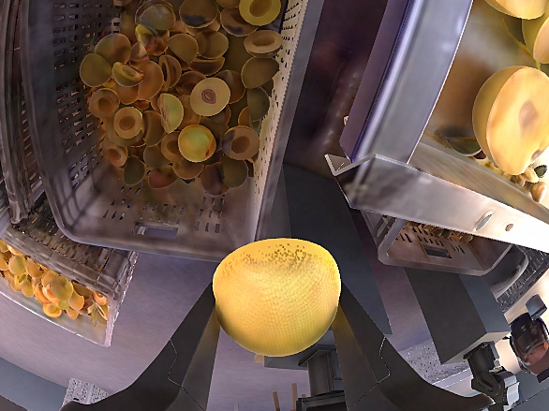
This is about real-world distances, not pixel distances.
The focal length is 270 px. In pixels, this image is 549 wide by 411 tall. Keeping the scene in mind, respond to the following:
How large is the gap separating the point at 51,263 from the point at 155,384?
56.5cm

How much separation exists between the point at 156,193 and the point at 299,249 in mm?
472

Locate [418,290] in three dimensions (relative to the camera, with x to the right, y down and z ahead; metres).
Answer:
(0.380, 0.217, 0.616)

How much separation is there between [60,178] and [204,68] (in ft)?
0.94

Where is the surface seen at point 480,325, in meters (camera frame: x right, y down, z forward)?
(0.425, 0.235, 0.402)

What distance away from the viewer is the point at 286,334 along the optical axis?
8.6 cm

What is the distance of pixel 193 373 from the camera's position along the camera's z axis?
0.238ft

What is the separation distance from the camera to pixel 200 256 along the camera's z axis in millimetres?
407

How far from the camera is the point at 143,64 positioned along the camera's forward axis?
366 millimetres

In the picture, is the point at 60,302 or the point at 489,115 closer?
the point at 489,115

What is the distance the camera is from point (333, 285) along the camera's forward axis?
9.5 centimetres

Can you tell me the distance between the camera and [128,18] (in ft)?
1.28

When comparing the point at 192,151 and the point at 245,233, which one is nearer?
the point at 192,151

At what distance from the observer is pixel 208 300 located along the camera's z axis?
0.321 ft

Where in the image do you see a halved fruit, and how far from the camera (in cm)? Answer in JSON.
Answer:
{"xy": [505, 126], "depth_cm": 10.7}

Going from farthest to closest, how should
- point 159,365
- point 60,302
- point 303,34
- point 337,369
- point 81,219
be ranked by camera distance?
1. point 60,302
2. point 81,219
3. point 337,369
4. point 303,34
5. point 159,365

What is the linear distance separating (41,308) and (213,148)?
74.1 cm

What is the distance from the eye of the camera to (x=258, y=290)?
8.7 centimetres
